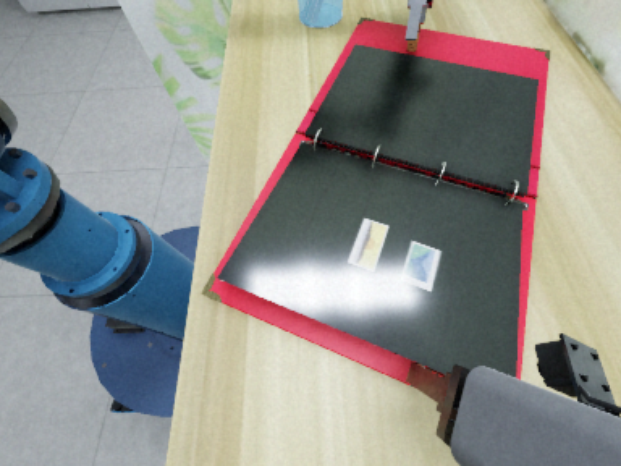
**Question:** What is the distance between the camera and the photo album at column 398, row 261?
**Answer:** 11.7 inches

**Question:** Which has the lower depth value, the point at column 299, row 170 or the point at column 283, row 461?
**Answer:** The point at column 283, row 461

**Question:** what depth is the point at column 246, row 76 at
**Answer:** 18.9 inches

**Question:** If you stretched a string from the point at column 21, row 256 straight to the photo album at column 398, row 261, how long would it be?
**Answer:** 16.2 inches

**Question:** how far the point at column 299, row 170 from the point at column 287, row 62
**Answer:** 9.9 inches

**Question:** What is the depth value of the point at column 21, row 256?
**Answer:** 12.4 inches

